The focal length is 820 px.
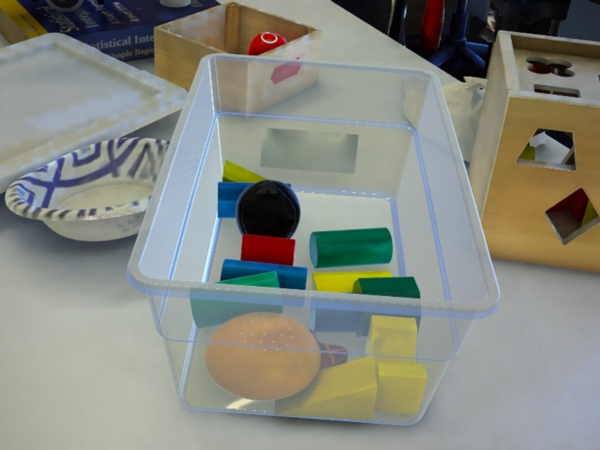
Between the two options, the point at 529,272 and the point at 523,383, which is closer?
the point at 523,383

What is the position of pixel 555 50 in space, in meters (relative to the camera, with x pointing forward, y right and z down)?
(0.703, 0.218, -0.149)

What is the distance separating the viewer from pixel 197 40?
94.0 cm

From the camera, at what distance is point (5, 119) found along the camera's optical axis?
0.740m

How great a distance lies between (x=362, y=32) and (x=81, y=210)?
616mm

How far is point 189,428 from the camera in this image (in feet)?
1.625

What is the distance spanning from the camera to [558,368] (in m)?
0.565

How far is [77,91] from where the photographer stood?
797 millimetres

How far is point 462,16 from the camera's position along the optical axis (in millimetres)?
2726

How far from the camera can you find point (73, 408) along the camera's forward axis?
50.2cm

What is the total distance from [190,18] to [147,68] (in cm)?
7.9

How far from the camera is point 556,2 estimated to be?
924 mm

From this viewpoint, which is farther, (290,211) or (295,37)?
(295,37)

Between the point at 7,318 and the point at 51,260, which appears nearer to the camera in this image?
the point at 7,318

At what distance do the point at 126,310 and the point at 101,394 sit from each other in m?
0.083

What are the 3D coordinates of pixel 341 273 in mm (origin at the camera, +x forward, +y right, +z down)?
(608, 31, 36)

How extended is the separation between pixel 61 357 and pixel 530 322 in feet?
1.095
